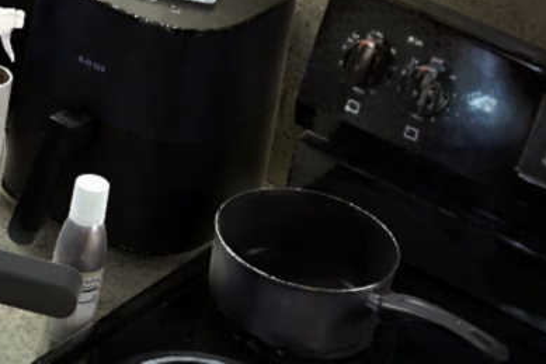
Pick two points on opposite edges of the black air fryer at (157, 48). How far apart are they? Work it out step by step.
Physical size ≈ 29.0 cm
Edge pixels: (31, 22), (283, 74)
Size in the image = √((283 - 31)² + (74 - 22)²) = 257 px
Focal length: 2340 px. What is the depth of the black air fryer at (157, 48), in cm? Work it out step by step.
Depth = focal length · physical size / size in the image = 2340 · 29.0 / 257 = 264.0 cm
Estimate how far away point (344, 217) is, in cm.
250.5
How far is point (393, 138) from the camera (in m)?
2.51
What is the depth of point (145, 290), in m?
2.44
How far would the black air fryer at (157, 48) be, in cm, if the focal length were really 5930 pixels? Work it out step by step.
Depth = focal length · physical size / size in the image = 5930 · 29.0 / 257 = 669.1 cm
